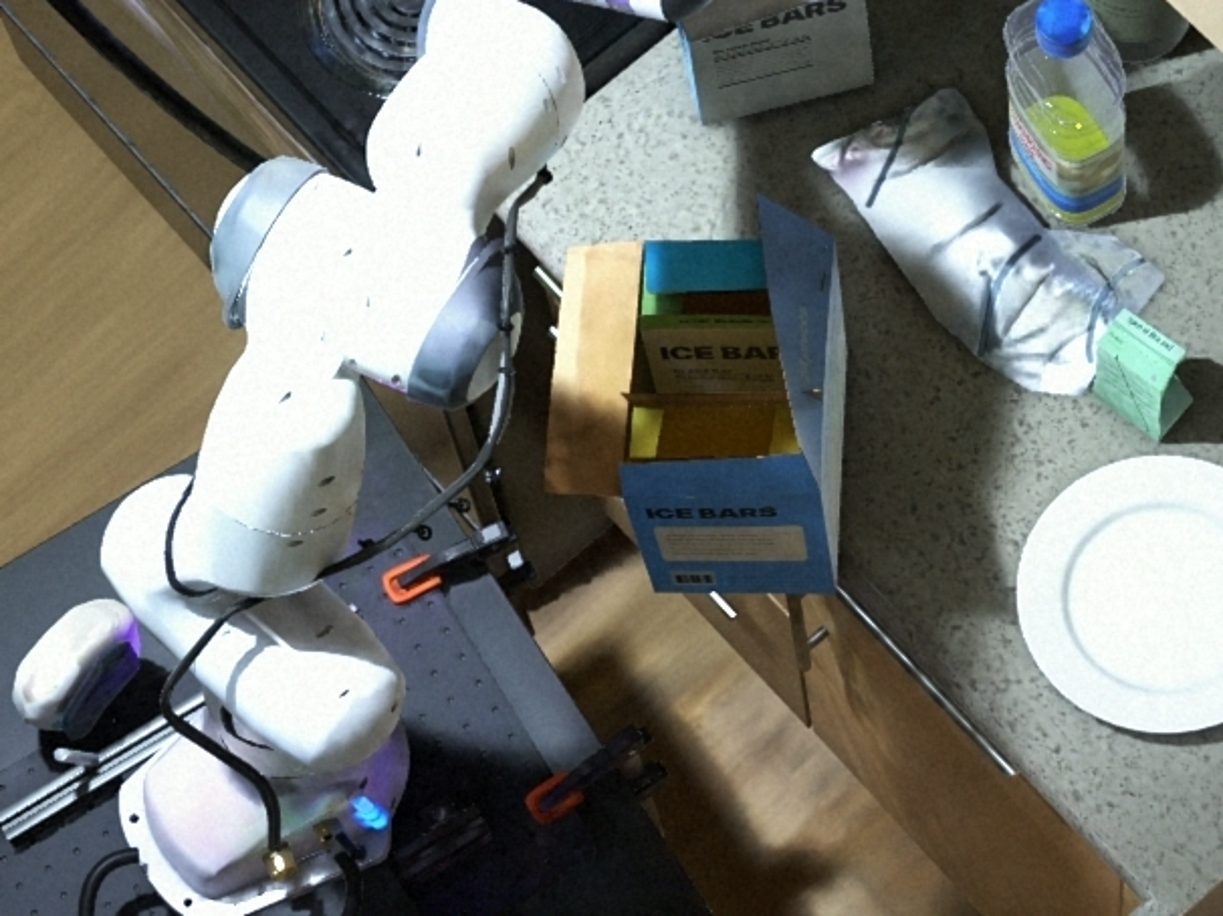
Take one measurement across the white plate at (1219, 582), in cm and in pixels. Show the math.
Real size ≈ 21.9 cm
Opposite edges: (1164, 455), (1164, 732)
Size in pixels = 732 - 455 = 277 px
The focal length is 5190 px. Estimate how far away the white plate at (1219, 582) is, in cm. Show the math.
Depth = focal length * real size / size in pixels = 5190 * 21.9 / 277 = 410.3 cm
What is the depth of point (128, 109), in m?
4.737
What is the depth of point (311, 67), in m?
4.128
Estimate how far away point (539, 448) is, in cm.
463.3
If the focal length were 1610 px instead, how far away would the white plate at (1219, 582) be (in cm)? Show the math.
Depth = focal length * real size / size in pixels = 1610 * 21.9 / 277 = 127.3 cm
